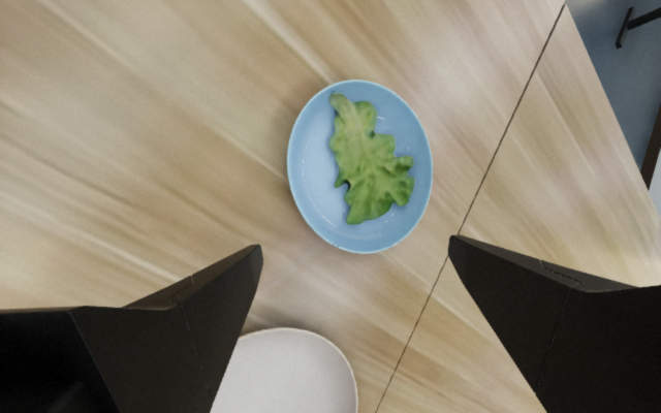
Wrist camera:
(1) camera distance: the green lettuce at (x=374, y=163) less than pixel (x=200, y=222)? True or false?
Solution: false
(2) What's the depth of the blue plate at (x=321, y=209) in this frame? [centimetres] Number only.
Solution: 28.0
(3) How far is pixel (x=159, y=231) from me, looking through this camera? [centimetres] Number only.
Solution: 21.7
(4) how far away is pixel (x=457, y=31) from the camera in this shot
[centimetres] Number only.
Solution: 37.9
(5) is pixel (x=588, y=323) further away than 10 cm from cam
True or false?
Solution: false
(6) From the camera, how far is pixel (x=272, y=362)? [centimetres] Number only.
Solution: 25.8
